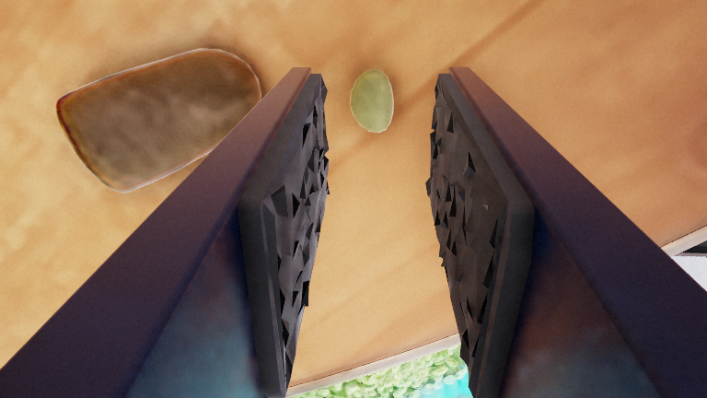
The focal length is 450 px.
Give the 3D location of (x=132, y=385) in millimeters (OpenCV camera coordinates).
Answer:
(-11, 9, 22)

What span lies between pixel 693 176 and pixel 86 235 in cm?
15.8

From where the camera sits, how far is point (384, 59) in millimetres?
99

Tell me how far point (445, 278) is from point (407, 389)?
1.458ft

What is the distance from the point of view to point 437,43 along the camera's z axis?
9.7 cm

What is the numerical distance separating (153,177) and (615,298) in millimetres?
99

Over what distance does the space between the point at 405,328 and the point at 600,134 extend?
7.5cm

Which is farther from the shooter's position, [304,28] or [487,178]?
[304,28]

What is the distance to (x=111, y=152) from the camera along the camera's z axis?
94mm

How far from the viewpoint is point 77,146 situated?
0.303ft

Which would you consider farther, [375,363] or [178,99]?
[375,363]

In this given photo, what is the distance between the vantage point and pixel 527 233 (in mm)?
38

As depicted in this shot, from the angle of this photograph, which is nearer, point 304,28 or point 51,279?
point 304,28

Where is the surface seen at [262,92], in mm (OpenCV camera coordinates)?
(-21, -25, 104)

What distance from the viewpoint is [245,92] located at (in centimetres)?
9.8

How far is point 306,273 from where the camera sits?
0.063 m

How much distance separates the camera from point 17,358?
0.023 metres

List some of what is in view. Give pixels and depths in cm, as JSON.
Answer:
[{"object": "shelled bean", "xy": [369, 97], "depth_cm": 9.6}]
